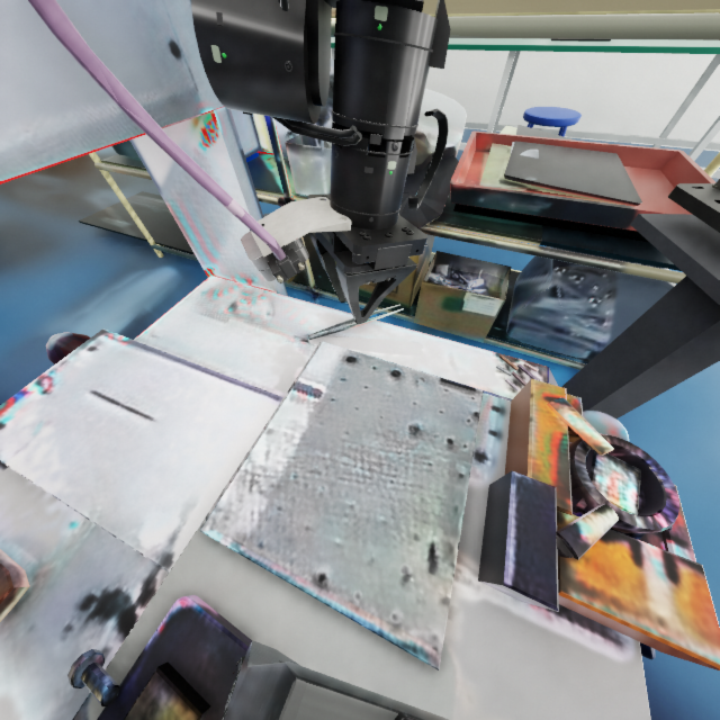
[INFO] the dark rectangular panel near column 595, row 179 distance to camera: 75.4 centimetres
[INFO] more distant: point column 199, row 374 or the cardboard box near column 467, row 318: the cardboard box near column 467, row 318
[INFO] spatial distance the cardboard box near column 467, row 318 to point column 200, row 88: 95.0 centimetres
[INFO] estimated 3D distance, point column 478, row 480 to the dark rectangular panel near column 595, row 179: 101.9 centimetres
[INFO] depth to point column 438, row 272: 107.6 centimetres
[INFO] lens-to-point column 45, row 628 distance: 16.4 centimetres
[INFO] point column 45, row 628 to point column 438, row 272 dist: 116.7 centimetres
